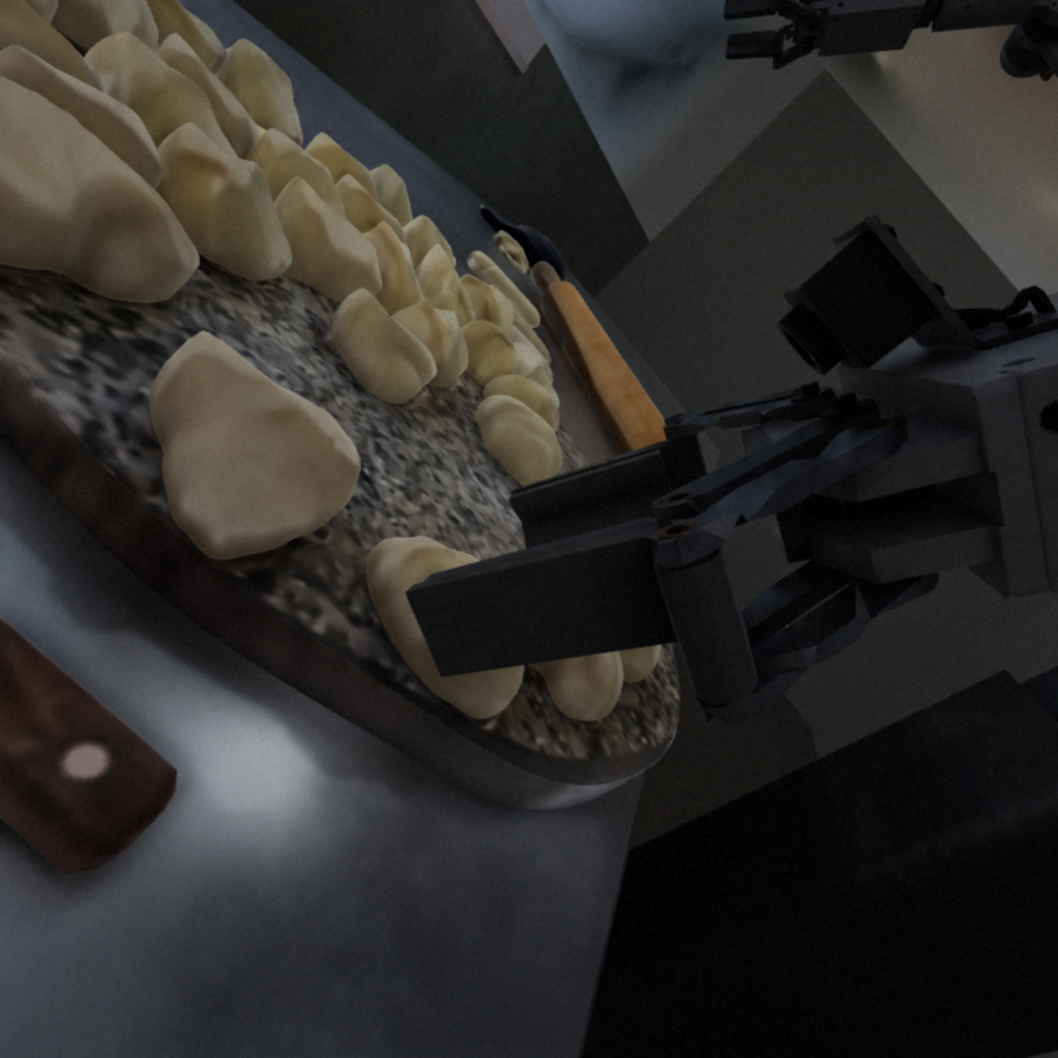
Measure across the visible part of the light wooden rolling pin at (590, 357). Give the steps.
Real size ≈ 6.2 cm
Endpoints: (573, 367), (614, 344)
Size in pixels = sqrt((614 - 573)^2 + (367 - 344)^2) = 47 px
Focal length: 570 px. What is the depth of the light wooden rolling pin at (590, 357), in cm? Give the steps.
Depth = focal length * real size / size in pixels = 570 * 6.2 / 47 = 75.2 cm
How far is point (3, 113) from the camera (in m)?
0.13
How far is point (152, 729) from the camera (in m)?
0.12
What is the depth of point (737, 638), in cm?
8.9
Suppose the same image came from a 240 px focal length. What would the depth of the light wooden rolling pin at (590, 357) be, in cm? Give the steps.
Depth = focal length * real size / size in pixels = 240 * 6.2 / 47 = 31.7 cm
